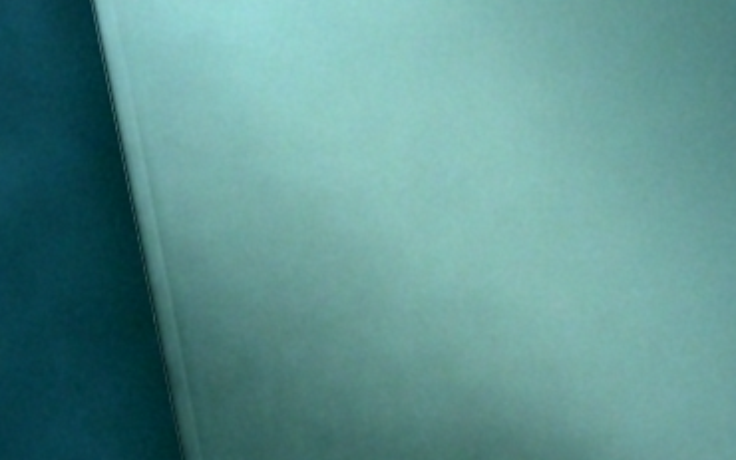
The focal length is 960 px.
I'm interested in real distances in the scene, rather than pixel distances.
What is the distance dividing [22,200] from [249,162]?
0.146 feet

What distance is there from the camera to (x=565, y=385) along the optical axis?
180 millimetres

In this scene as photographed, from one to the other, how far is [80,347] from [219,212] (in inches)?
1.64

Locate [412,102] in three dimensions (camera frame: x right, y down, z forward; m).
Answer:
(0.008, -0.022, 0.167)

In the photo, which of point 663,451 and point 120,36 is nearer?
point 120,36

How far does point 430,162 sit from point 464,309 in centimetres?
2.8

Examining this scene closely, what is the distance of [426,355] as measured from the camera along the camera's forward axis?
174mm

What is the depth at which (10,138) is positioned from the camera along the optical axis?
177mm

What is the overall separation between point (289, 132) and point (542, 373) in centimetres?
6.4

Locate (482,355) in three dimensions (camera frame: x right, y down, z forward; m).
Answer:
(0.021, 0.023, 0.176)

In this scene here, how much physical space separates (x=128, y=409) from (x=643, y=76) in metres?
0.115

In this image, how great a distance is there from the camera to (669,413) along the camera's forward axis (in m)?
0.184

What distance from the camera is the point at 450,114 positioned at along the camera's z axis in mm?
169

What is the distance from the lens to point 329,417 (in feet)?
0.566

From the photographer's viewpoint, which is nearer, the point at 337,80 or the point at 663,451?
the point at 337,80

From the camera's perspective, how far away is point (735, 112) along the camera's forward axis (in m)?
0.178

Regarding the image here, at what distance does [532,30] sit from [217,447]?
9.2cm

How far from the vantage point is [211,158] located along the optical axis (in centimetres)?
16.4

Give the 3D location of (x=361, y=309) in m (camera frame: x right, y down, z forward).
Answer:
(-0.001, 0.014, 0.171)

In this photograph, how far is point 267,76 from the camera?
16.3 centimetres
